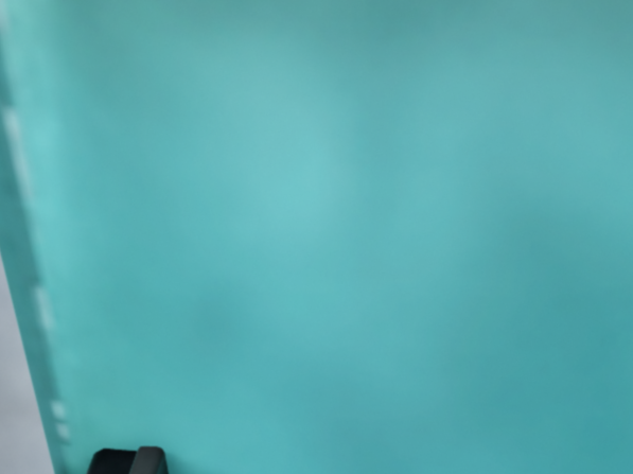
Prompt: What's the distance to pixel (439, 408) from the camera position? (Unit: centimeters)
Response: 6.9

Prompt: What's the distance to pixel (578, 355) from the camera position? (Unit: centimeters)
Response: 6.5

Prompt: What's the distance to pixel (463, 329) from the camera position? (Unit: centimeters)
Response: 6.5

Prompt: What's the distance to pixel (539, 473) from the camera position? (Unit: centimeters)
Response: 7.0

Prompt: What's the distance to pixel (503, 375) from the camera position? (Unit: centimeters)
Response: 6.7

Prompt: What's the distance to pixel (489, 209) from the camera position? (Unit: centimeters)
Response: 6.1

